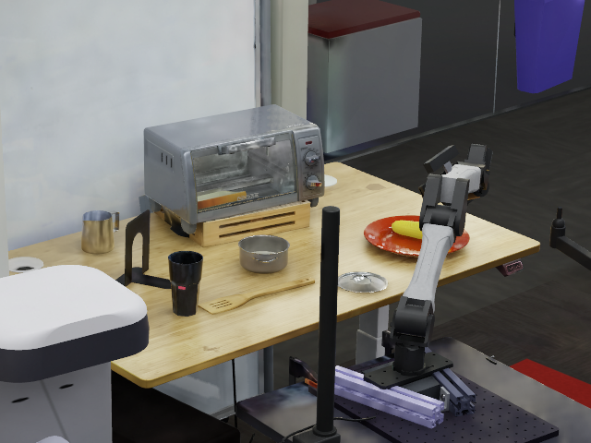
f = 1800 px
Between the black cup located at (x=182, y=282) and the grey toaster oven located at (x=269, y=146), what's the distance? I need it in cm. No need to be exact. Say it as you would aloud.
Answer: Fifty-four centimetres
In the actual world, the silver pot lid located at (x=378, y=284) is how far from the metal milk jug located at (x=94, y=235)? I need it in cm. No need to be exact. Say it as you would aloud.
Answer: Sixty-eight centimetres
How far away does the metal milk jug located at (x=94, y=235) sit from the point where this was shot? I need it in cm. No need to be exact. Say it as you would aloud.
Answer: Four hundred twenty-three centimetres
